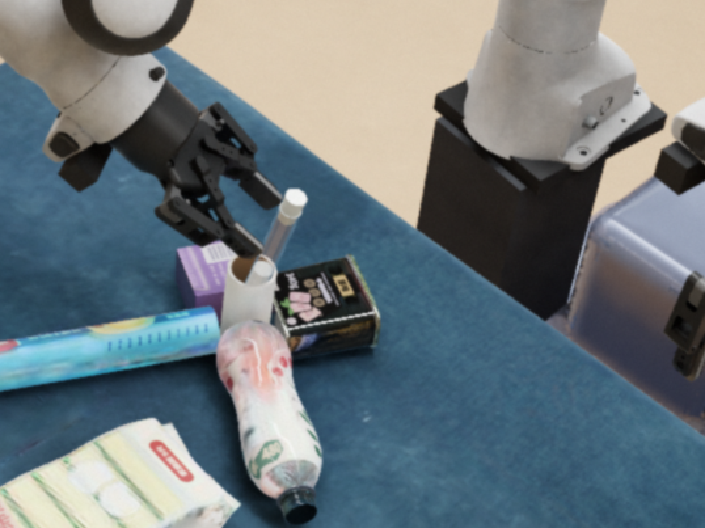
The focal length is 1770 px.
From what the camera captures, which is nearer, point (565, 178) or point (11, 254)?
point (11, 254)

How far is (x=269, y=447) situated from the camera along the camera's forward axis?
1.547 meters

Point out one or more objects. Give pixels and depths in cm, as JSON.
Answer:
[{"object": "clear tube", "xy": [274, 239], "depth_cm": 158.9}, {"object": "drink bottle", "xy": [277, 404], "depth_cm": 157.8}]

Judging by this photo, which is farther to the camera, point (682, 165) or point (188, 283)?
point (188, 283)

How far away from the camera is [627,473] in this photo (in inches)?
64.78

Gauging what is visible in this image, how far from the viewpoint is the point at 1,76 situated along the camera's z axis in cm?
195.0

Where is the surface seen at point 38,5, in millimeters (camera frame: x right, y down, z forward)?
(-254, -209, 1435)

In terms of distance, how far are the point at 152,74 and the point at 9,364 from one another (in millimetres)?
312

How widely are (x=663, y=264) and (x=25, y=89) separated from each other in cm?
71.4

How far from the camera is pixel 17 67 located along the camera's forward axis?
1.467m

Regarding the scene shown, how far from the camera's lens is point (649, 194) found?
1894 millimetres

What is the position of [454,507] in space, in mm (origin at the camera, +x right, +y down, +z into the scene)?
(91, 219, 1597)

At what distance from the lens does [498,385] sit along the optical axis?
1706 millimetres

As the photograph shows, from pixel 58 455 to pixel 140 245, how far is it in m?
0.277

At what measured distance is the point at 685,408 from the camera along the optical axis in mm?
1893

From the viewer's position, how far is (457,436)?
65.19 inches

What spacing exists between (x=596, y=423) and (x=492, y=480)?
12.9 centimetres

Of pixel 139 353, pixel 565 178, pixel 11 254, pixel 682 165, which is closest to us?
pixel 682 165
